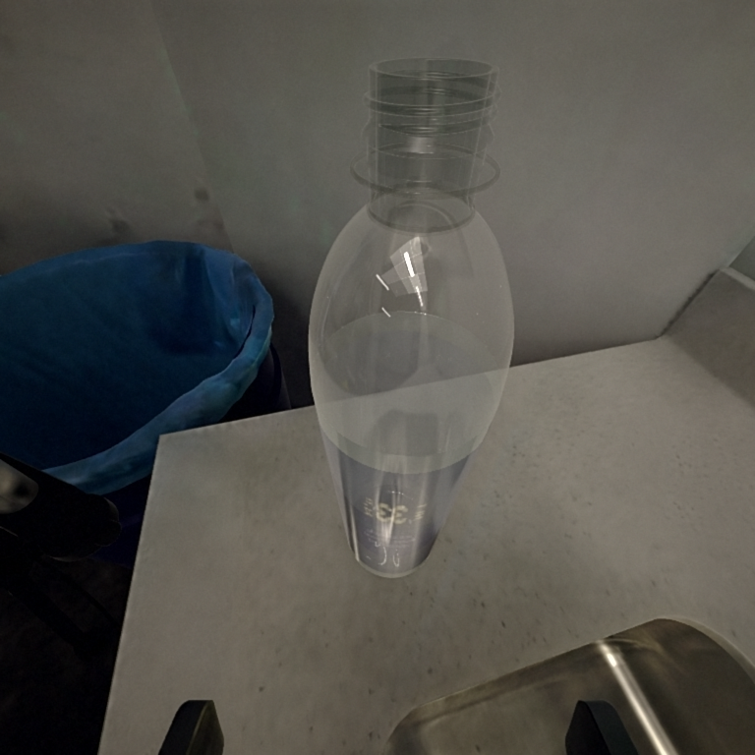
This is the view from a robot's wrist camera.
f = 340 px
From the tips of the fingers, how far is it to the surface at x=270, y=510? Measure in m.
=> about 0.23 m
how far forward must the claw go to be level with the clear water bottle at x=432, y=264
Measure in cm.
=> about 2 cm
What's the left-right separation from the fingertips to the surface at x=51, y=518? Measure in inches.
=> left: 5 in
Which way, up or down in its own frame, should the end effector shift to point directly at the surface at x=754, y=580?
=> down
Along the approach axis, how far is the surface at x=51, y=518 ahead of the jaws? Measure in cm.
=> about 4 cm
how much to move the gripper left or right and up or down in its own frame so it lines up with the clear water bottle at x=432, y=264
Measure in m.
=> right: 0.01 m; up: 0.10 m
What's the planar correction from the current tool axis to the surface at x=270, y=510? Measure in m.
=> left: 0.10 m; down: 0.10 m
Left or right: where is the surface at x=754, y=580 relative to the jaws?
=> right
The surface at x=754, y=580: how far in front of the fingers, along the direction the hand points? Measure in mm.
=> about 130 mm
